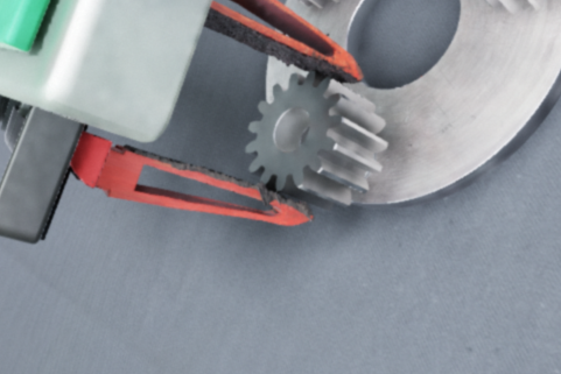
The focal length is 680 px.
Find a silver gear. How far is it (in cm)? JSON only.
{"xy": [334, 131], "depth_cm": 21.4}
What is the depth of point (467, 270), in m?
0.217
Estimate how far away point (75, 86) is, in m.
0.113
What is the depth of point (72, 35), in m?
0.112
